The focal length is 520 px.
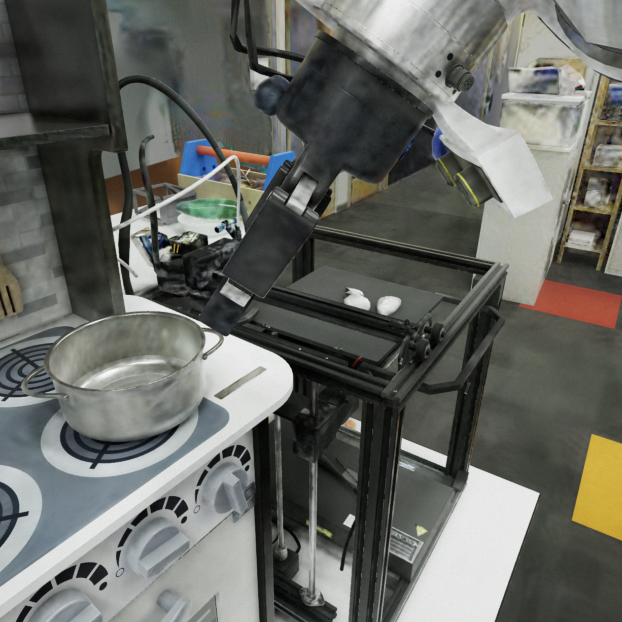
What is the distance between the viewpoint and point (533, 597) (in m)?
1.779

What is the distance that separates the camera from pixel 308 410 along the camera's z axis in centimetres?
64.2

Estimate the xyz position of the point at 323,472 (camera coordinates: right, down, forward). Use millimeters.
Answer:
(23, 301, 976)

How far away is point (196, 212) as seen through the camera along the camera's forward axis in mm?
951

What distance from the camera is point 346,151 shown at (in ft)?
0.895

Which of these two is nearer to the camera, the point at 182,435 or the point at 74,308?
the point at 182,435

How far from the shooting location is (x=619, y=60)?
0.231 meters

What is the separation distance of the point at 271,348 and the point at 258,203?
0.314 meters

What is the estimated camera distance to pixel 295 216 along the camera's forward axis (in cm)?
25.4

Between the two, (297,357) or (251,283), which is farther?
(297,357)

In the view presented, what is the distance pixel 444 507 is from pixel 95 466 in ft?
2.312

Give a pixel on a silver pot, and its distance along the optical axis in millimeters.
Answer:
(126,367), 475 millimeters

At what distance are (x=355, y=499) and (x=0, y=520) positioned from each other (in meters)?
0.682

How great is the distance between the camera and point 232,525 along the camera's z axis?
1.532 ft

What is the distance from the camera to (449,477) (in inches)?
40.50

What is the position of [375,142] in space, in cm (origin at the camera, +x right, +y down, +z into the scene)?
(3.3, -8.8, 27.4)

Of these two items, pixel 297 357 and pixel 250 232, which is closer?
pixel 250 232

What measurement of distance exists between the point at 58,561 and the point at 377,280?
2.190 feet
